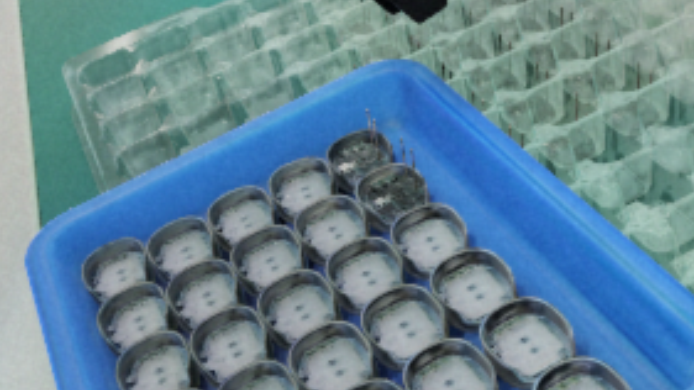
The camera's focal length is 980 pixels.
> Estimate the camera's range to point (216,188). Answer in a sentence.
Point (216,188) is at a depth of 0.40 m.
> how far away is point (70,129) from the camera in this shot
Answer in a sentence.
Seen from the camera, point (70,129) lies at a depth of 0.53 m.
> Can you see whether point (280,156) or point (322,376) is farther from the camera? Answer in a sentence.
Between point (280,156) and point (322,376), the object deeper in the scene is point (280,156).
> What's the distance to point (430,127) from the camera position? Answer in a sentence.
The distance between the lens and point (430,127) is 0.39 m.
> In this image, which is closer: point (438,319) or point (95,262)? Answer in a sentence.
Checking point (438,319) against point (95,262), the one with less depth is point (438,319).
